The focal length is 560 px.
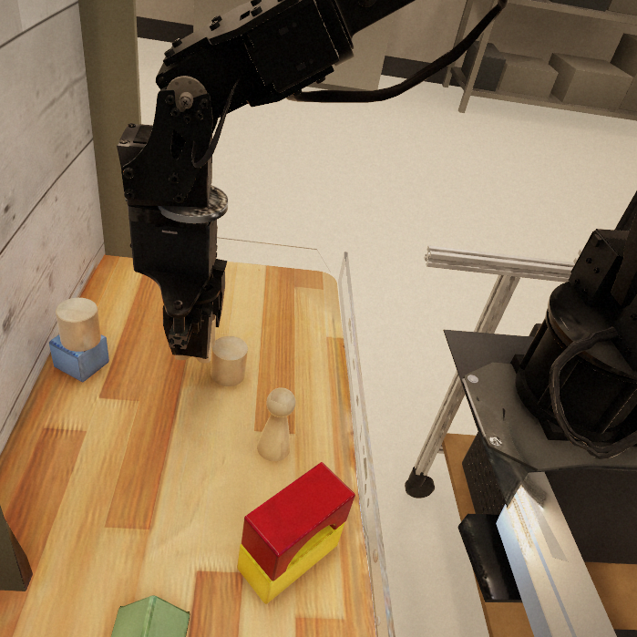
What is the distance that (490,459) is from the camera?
1.345 feet

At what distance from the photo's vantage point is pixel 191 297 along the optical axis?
32.3 centimetres

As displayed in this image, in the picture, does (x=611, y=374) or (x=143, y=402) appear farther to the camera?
(x=143, y=402)

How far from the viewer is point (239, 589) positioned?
0.332 meters

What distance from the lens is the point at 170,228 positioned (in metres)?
0.318

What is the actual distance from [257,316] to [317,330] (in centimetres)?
5.9

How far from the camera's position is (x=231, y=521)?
365 mm

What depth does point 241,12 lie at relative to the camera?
0.255 m

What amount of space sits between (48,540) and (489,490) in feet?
1.997

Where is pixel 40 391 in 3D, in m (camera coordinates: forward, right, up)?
(0.422, -0.211, -0.055)

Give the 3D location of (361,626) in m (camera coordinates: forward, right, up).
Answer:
(0.327, 0.025, -0.181)

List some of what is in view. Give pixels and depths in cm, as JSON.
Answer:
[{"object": "red arch", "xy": [305, 509], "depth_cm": 31.4}, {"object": "blue cube", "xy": [66, 361], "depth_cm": 42.6}, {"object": "yellow block", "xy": [319, 539], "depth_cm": 33.3}, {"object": "green triangular prism", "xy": [142, 635], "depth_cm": 28.8}, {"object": "cylinder", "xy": [77, 311], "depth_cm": 40.9}]

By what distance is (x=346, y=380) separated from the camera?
1.580ft

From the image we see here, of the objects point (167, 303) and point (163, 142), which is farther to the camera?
point (167, 303)

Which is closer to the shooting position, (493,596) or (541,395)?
(493,596)

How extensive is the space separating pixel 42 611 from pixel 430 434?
2.340ft

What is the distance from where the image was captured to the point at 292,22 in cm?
23.3

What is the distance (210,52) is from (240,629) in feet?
0.999
